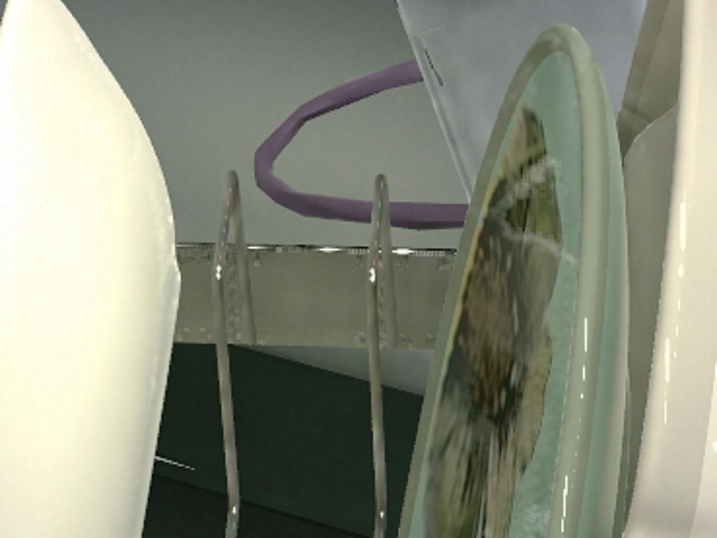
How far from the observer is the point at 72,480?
549mm

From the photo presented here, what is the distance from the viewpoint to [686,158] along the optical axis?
20.99 inches

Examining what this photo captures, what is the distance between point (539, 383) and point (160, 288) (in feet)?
0.309

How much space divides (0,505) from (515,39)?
0.330 metres

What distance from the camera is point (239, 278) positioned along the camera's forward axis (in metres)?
0.747

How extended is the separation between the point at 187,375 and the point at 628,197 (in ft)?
1.811

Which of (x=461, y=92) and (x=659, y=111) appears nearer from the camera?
(x=659, y=111)

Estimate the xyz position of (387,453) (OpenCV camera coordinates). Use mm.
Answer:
(9, 58, 1172)

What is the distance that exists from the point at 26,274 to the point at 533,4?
0.303 m

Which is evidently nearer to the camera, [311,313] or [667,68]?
[667,68]

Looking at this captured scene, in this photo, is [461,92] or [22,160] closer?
[22,160]

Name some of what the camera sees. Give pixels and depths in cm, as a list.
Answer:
- silver dish rack (346,292): 75.1 cm
- mint green plate (552,195): 65.4 cm

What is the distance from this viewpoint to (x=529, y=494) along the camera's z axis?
2.109ft

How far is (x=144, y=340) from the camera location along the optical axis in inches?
22.65

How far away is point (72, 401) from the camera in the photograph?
551 millimetres

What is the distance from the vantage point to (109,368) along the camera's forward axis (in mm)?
561

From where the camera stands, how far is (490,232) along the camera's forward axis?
69.3cm

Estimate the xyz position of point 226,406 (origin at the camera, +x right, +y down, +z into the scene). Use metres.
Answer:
(-0.025, 0.027, 0.722)
